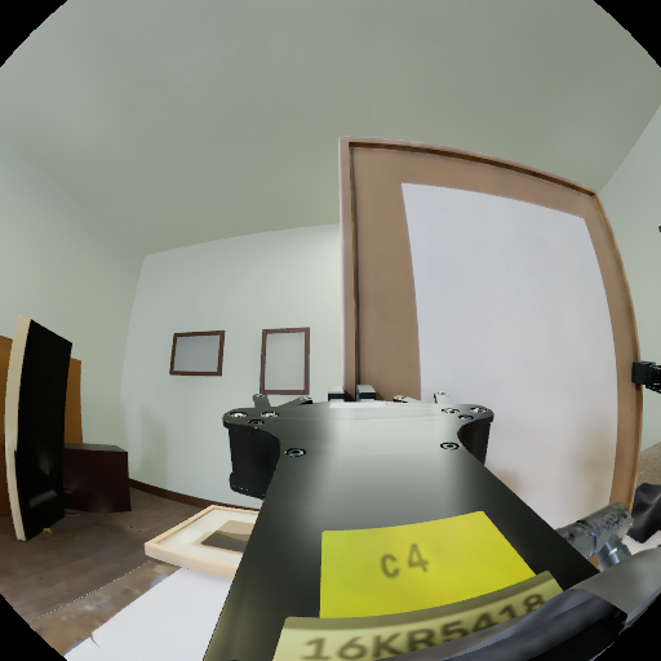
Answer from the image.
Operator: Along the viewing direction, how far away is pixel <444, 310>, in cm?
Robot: Pixel <444, 310> sits about 16.4 cm away.
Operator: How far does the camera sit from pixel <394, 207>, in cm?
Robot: 17.8 cm.
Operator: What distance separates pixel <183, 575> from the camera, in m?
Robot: Looks like 0.218 m.
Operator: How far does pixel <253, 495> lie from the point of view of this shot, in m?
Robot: Looks like 0.078 m.
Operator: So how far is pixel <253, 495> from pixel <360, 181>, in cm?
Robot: Best guess: 19.1 cm.
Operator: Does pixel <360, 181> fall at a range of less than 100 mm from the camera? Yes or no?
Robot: no
